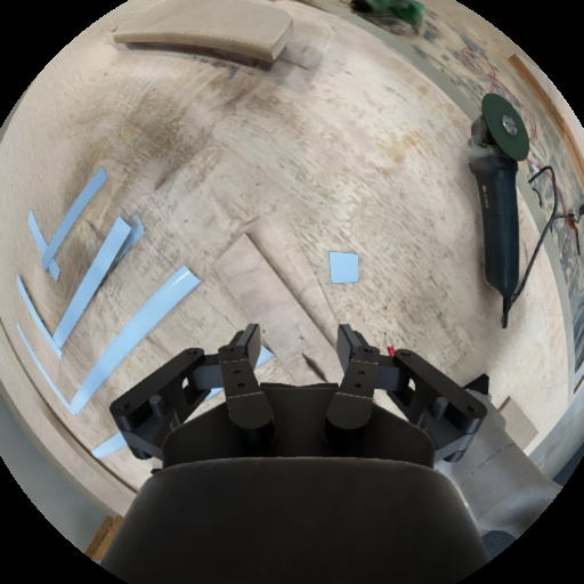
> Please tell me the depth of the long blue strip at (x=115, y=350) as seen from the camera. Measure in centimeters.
31.9 cm
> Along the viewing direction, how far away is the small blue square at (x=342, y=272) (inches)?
11.1 in
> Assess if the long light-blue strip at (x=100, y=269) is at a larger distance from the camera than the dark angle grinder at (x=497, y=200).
Yes
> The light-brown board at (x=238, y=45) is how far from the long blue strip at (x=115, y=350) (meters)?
0.515 m
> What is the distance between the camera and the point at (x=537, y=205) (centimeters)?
25.2 cm
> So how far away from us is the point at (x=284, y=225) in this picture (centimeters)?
27.5 cm
